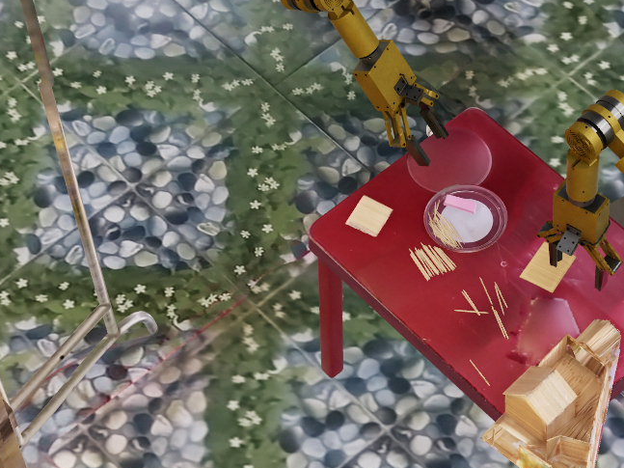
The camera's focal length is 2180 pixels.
> Nearer to camera: point column 616, row 121, or the small square tan panel at column 367, row 212?
The nearer one is point column 616, row 121.
> What's the camera's distance to the wooden model house at column 564, row 421?
Its depth is about 12 ft.
> What's the length of the vector from the small square tan panel at column 367, row 212 to the wooden model house at column 564, row 421?
I get 2 ft.
> Camera distance of point column 573, row 413?
I'd say 12 ft.
> Tell me how far into the scene the clear round plastic dish at column 470, row 227 sits, measured from the camera.
I'd estimate 13 ft.
